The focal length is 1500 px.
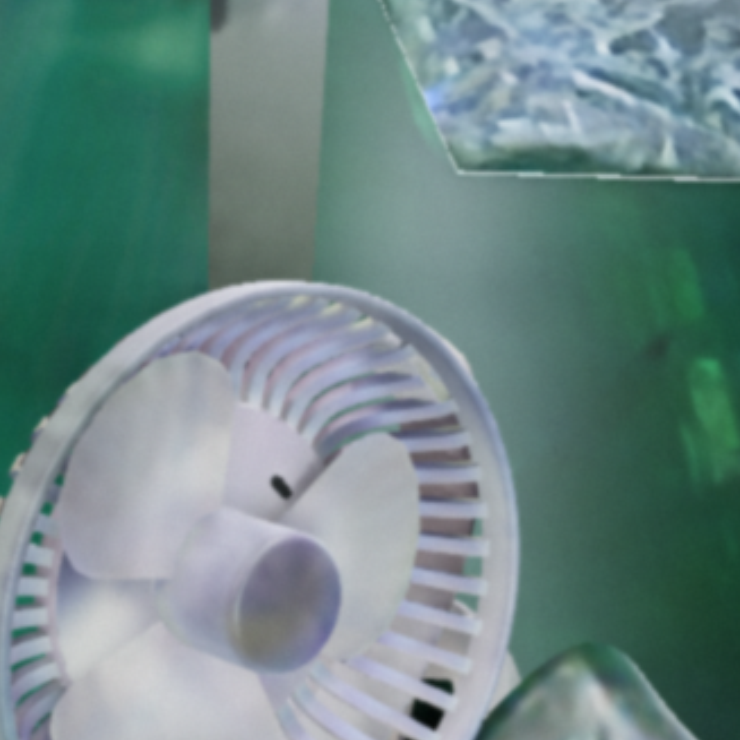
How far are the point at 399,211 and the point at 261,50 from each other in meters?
0.176

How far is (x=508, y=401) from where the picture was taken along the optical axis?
0.596 m

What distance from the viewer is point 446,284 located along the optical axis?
0.654m

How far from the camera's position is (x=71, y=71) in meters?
0.777

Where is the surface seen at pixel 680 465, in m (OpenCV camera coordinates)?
(0.119, 0.036, 0.574)

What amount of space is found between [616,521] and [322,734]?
176 millimetres

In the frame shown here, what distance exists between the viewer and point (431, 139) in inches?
29.44

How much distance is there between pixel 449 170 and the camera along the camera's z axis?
0.726 metres

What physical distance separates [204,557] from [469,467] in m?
0.080

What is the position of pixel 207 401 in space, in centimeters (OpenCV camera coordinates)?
(-3.9, 0.8, 35.8)

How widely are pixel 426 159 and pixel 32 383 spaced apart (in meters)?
0.241

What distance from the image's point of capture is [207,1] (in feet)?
2.789

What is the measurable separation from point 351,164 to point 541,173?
0.302ft

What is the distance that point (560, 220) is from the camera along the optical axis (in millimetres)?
699

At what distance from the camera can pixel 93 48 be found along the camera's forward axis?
31.40 inches

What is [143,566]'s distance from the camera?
13.52 inches

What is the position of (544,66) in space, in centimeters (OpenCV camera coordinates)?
(8.9, -15.5, 76.8)
